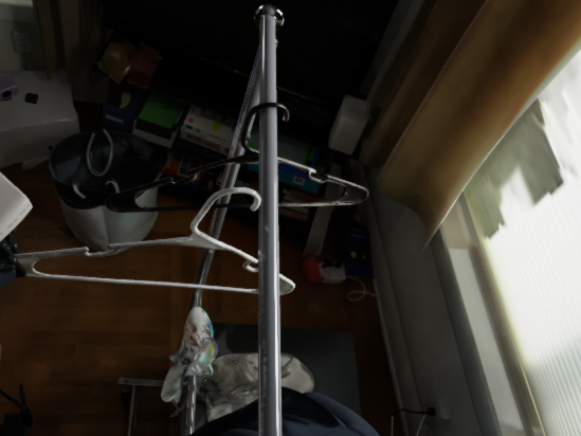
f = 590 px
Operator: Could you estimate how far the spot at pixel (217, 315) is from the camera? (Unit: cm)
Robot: 237cm
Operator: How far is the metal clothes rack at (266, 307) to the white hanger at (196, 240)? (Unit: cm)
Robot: 14cm
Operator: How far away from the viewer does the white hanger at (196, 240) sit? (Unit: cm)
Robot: 68cm
